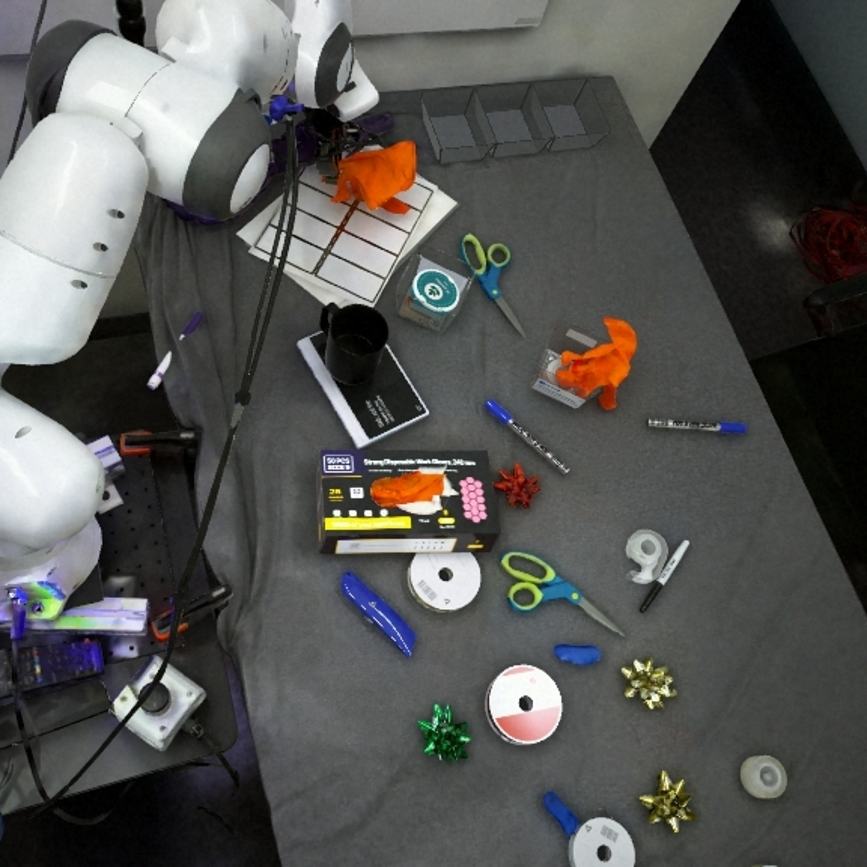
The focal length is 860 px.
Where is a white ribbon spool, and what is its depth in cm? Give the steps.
Position in the image: (467, 574)
Edges: (408, 582), (480, 582)
Span in the image = 480 - 408 = 72 px
Actual span ≈ 10.1 cm
Depth = focal length * actual span / span in the image = 860 * 10.1 / 72 = 120.6 cm
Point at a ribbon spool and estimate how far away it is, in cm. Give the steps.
Position in the image: (515, 723)
Edges: (523, 665), (523, 745)
Span in the image = 745 - 665 = 80 px
Actual span ≈ 10.0 cm
Depth = focal length * actual span / span in the image = 860 * 10.0 / 80 = 107.5 cm
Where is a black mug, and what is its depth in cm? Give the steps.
Position in the image: (358, 336)
Edges: (353, 304), (353, 384)
Span in the image = 384 - 304 = 80 px
Actual span ≈ 11.9 cm
Depth = focal length * actual span / span in the image = 860 * 11.9 / 80 = 127.9 cm
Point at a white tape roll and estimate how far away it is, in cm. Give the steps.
Position in the image: (762, 780)
Edges: (740, 776), (787, 776)
Span in the image = 787 - 740 = 47 px
Actual span ≈ 6.0 cm
Depth = focal length * actual span / span in the image = 860 * 6.0 / 47 = 109.8 cm
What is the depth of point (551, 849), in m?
1.088
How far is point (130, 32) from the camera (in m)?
1.125
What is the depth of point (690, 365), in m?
1.425
